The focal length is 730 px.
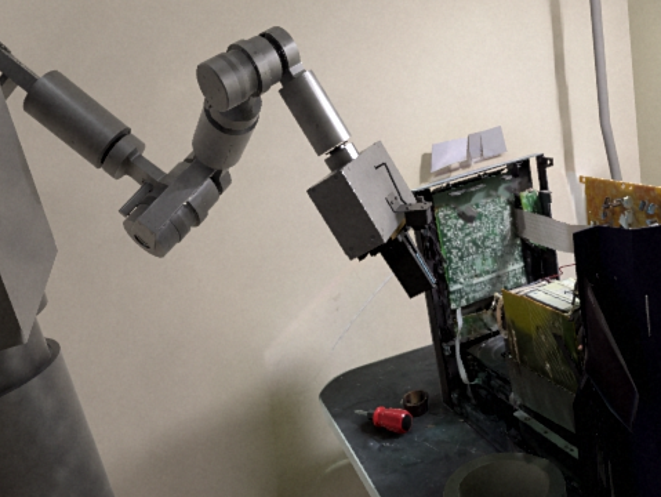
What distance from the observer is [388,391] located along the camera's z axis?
105.8 centimetres

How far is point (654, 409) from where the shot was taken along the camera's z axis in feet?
2.141

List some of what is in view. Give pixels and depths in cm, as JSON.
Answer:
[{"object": "large tape roll", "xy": [531, 476], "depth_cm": 74.6}]

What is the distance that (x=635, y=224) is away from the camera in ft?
2.630

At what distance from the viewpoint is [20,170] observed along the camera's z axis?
69.1cm

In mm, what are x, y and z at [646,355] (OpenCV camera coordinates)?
(282, 96, 640)

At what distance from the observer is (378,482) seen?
85.5cm

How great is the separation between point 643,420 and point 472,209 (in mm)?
373

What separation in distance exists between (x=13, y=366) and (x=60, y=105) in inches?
15.88

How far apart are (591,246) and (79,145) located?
24.17 inches

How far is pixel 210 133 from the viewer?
81.4 cm

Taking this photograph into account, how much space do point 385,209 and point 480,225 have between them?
0.261 m

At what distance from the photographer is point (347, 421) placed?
1.001 metres

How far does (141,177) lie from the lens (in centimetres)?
92.7

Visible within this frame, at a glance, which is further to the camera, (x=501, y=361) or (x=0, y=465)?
(x=501, y=361)

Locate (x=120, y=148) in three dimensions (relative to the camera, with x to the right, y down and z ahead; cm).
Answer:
(-25.7, -12.2, 90.2)
